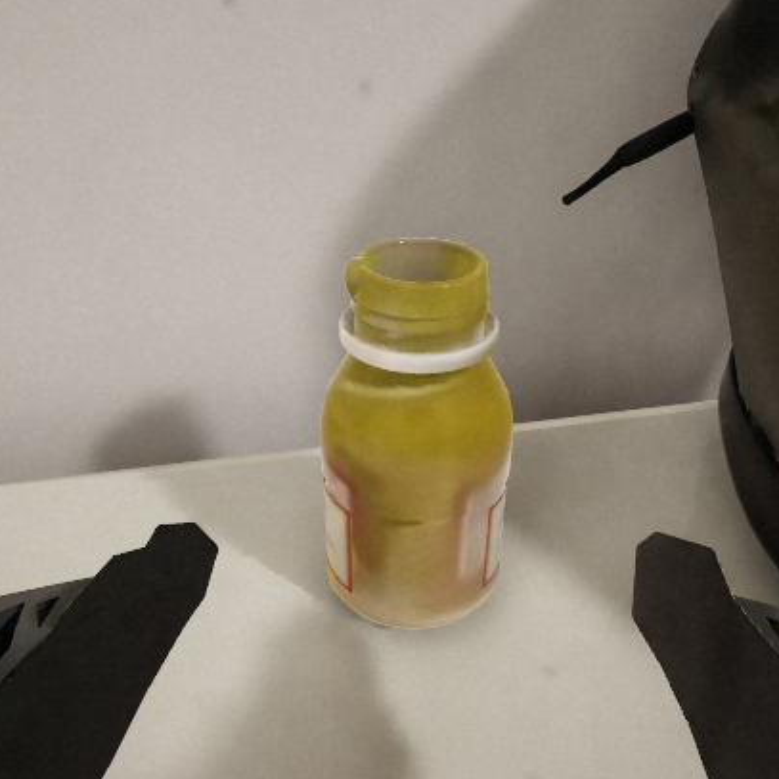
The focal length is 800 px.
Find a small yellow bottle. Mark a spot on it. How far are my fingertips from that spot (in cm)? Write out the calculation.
Where the fingertips would meet: pixel (403, 553), depth ≈ 12.4 cm
Small yellow bottle: pixel (427, 427), depth ≈ 15.2 cm
Forward = object depth - fingertip depth = 15.2 - 12.4 = 2.8 cm
Right of the fingertips ≈ 0.4 cm
Down from the fingertips ≈ -1.8 cm
Distance = √(forward² + right² + down²) = √(2.8² + 0.4² + (-1.8)²) = 3.4 cm
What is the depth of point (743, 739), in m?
0.089
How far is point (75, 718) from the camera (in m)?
0.087
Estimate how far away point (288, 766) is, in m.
0.149
